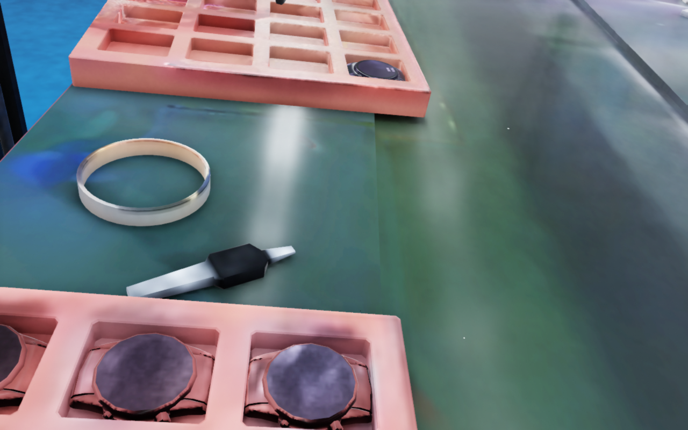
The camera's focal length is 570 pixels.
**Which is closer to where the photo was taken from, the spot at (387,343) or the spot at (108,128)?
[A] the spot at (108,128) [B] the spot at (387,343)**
B

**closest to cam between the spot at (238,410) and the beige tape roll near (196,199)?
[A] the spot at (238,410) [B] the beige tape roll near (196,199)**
A

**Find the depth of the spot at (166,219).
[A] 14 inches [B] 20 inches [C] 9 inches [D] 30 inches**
A

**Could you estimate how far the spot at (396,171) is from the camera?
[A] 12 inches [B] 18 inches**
B

